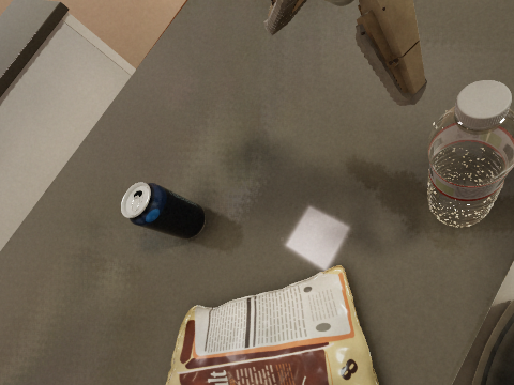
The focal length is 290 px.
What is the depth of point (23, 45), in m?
1.043
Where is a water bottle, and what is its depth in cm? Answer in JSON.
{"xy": [457, 202], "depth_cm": 26.3}
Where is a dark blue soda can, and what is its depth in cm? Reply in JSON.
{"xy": [154, 214], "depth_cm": 40.6}
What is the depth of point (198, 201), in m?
0.527
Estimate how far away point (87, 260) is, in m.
0.595
